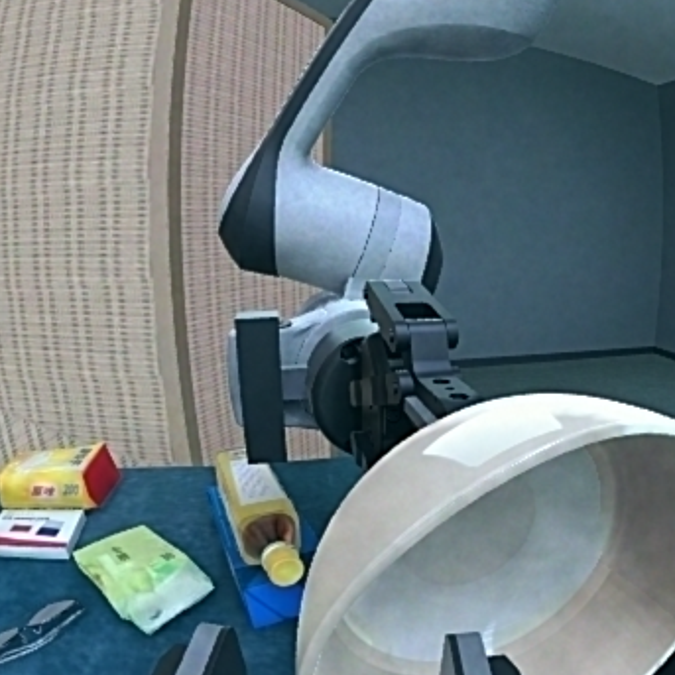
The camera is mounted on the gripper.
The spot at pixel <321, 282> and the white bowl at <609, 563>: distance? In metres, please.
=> 0.283 m.
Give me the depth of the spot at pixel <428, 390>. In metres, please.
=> 0.146 m.
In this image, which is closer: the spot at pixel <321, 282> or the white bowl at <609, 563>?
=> The white bowl at <609, 563>.
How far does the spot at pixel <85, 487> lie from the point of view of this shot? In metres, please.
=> 0.534 m.
